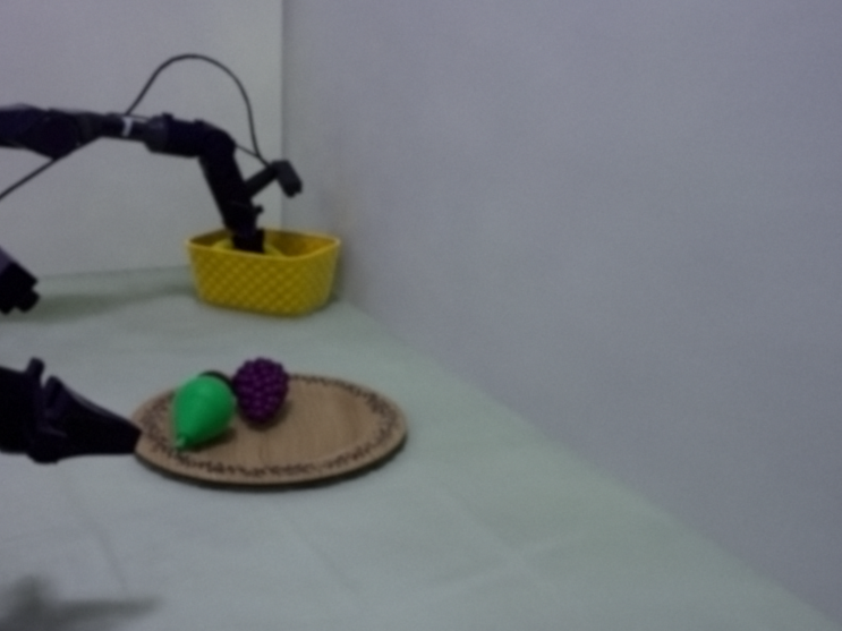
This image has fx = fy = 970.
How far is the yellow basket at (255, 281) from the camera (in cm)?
153.3
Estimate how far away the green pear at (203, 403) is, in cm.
106.2
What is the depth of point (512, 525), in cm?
93.8
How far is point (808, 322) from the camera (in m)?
0.805
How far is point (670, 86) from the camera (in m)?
0.919
